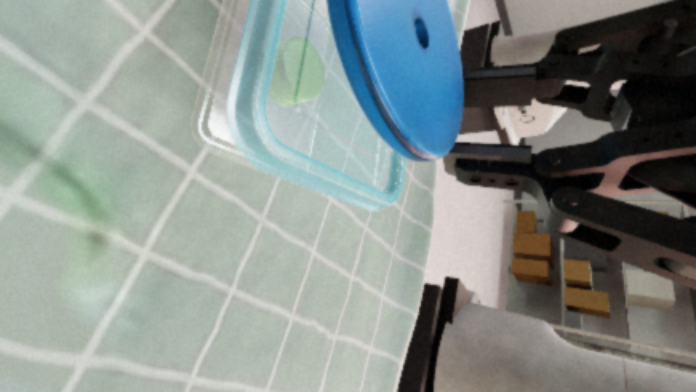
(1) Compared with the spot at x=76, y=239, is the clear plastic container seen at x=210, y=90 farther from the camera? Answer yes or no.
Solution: Yes.
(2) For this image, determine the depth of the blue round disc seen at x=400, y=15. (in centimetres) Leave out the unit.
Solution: 12.3
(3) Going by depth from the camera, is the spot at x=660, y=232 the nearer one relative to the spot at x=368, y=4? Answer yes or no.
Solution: No.
